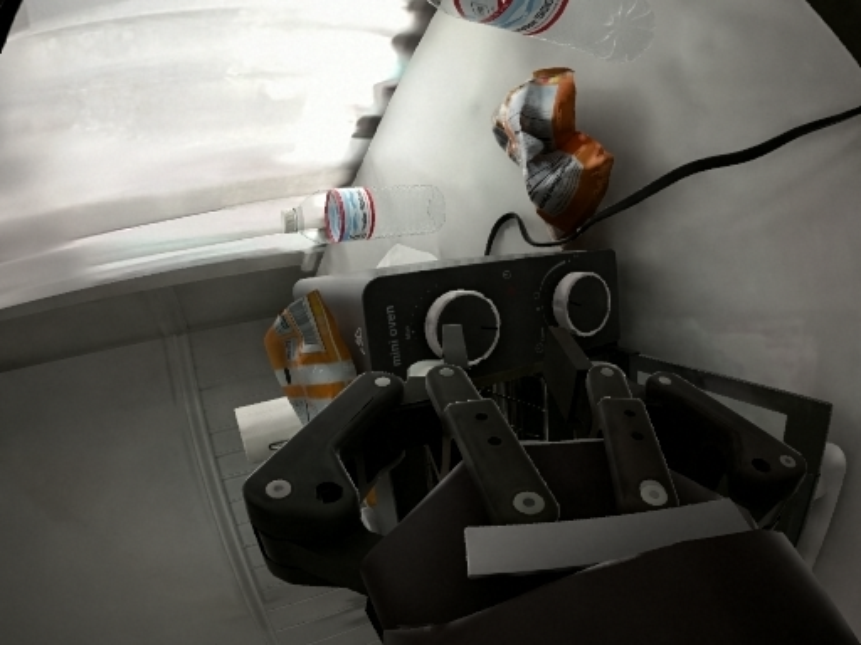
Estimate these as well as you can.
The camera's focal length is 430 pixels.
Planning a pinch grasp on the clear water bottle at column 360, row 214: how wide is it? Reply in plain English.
In reality, the clear water bottle at column 360, row 214 is 6.0 centimeters wide.
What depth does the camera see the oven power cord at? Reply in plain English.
From the look of it, the oven power cord is 18.4 centimeters from the camera.
